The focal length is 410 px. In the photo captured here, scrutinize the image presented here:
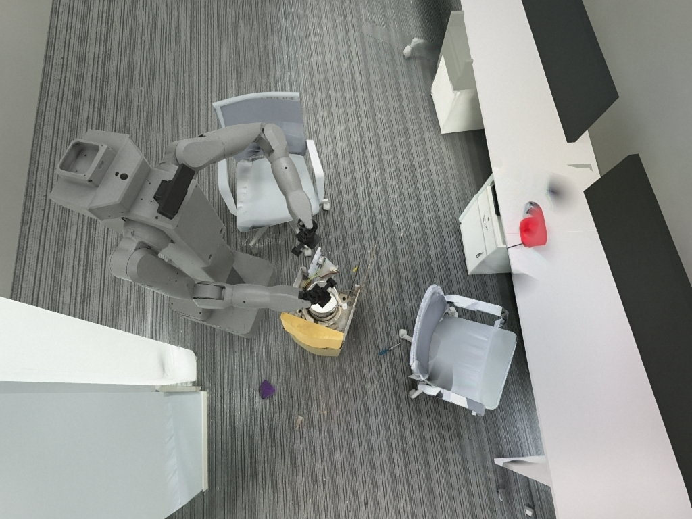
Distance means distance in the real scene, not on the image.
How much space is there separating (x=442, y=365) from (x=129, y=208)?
1.79 meters

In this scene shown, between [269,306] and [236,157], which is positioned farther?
[236,157]

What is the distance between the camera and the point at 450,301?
7.552 ft

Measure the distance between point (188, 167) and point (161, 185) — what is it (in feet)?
0.33

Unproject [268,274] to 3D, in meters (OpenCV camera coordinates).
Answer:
(-0.501, 0.094, 2.680)

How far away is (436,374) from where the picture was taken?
7.702ft

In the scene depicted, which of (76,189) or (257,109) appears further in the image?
(257,109)

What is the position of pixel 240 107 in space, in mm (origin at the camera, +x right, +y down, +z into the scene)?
(-598, -858, 2340)

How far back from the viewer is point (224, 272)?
210.4 cm

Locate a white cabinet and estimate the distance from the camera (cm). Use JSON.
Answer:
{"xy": [474, 237], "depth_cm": 276.3}

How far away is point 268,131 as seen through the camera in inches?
69.53

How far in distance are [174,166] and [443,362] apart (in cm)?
173.8

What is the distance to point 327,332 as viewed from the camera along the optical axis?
1.93 meters

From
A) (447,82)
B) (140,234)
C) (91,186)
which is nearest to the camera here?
(91,186)

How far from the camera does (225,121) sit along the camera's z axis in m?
2.38

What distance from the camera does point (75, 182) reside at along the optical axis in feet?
4.16

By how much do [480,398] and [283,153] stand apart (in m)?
1.69

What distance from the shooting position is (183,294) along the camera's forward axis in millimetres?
1625

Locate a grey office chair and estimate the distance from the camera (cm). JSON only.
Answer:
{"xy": [447, 353], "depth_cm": 237.8}
